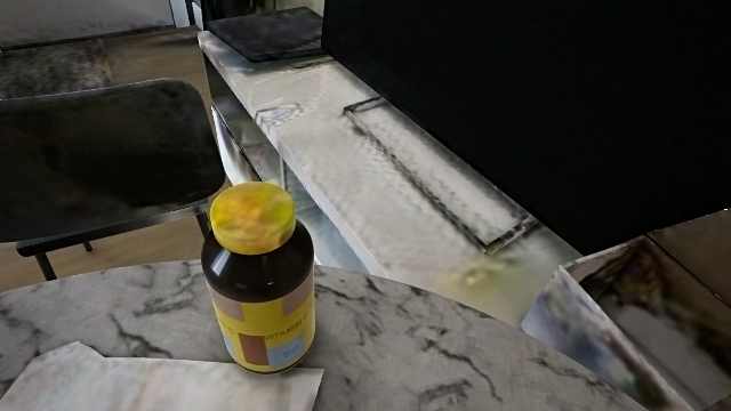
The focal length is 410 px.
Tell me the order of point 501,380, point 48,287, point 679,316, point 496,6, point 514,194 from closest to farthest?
point 501,380
point 48,287
point 679,316
point 496,6
point 514,194

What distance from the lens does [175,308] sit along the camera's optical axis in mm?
394

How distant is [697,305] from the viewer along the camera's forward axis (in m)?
0.48

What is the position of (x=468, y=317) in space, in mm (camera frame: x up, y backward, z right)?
(-114, -415, 105)

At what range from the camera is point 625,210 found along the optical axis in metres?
0.55

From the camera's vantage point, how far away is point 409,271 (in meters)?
0.62

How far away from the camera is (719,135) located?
17.46 inches

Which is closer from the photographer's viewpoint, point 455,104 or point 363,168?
point 455,104

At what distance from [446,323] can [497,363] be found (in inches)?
2.30

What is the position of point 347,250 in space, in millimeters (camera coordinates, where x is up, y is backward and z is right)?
(-101, -911, -39)

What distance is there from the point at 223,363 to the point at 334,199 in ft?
1.33

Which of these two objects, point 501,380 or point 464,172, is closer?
point 501,380

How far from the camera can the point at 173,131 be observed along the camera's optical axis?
0.70m

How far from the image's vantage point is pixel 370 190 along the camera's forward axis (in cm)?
75.2

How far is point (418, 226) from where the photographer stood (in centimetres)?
69.4

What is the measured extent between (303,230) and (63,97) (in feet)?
1.66

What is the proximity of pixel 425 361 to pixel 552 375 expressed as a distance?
118mm
